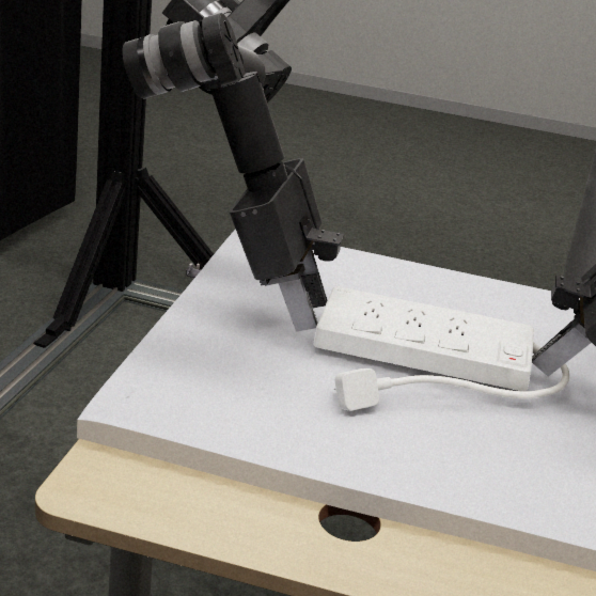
Q1. how far is the white power cord at (x=353, y=395) from the white power strip at (x=411, y=327) in real life
Answer in a sentence.
A1. The white power cord at (x=353, y=395) lies at a distance from the white power strip at (x=411, y=327) of about 13.3 cm.

Q2. Can you estimate how far point (x=324, y=532) is from point (x=56, y=281)? Answer in a sentence.
A2. Between point (x=56, y=281) and point (x=324, y=532), the distance is 180.8 cm.

Q3. Answer this for the image: point (x=261, y=581) closer to the camera than point (x=143, y=318)? Answer yes or no.
A3. yes

Q4. Am I right that point (x=563, y=575) is closer to the camera than the white power strip at (x=411, y=327), or not? Answer yes or no.
A4. yes

Q5. Please compare the white power cord at (x=353, y=395) and point (x=35, y=89) and say which is nearer to the camera. Answer in a sentence.
A5. Out of the white power cord at (x=353, y=395) and point (x=35, y=89), closest to the camera is the white power cord at (x=353, y=395).

Q6. Which is closest to the camera between point (x=22, y=407) and point (x=324, y=532)? Answer in a sentence.
A6. Between point (x=22, y=407) and point (x=324, y=532), the one closer to the camera is point (x=324, y=532).

